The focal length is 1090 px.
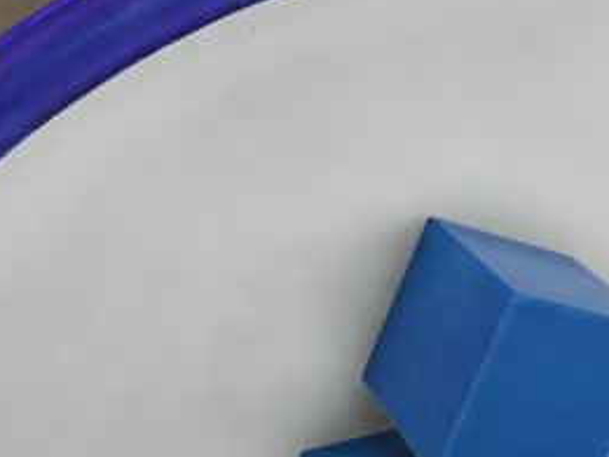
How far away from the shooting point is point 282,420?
4.59 inches

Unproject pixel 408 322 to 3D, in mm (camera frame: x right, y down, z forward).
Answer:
(11, 9, 110)

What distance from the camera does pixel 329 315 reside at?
0.373 ft

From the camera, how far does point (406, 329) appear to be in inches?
4.33

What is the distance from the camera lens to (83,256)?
0.098 meters

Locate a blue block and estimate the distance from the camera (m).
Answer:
(518, 333), 0.096 m

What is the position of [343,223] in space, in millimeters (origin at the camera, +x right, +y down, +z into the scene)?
(4, 0, 109)

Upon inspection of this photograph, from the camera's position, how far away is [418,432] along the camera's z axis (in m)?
0.103

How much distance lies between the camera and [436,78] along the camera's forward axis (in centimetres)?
10.3

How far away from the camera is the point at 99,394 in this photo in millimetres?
105

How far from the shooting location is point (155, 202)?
99mm
